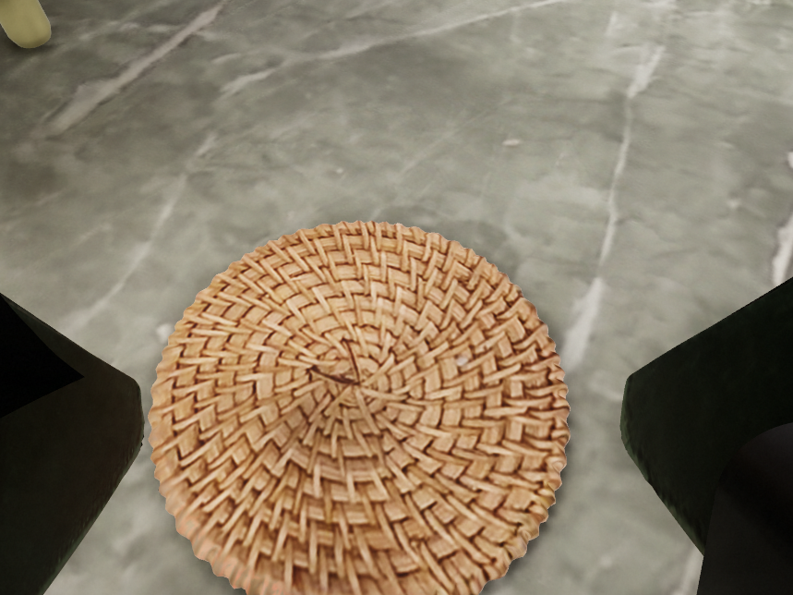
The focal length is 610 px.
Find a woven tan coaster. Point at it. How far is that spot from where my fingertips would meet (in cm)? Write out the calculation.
Where the fingertips would meet: at (386, 354), depth ≈ 10.2 cm
Woven tan coaster: at (309, 413), depth ≈ 14.4 cm
Forward = object depth - fingertip depth = 14.4 - 10.2 = 4.2 cm
Right of the fingertips ≈ -1.7 cm
Down from the fingertips ≈ 2.2 cm
Straight-line distance = √(forward² + right² + down²) = √(4.2² + (-1.7)² + 2.2²) = 5.0 cm
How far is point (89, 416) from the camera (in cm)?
9.0
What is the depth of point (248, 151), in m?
0.202
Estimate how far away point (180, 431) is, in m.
0.142
